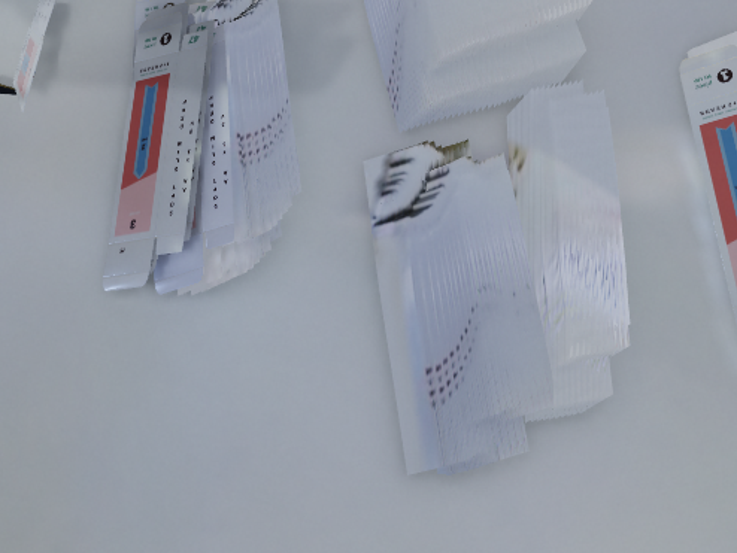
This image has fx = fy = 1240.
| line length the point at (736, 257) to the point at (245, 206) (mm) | 357 |
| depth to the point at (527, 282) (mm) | 876 |
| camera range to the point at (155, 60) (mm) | 1006 |
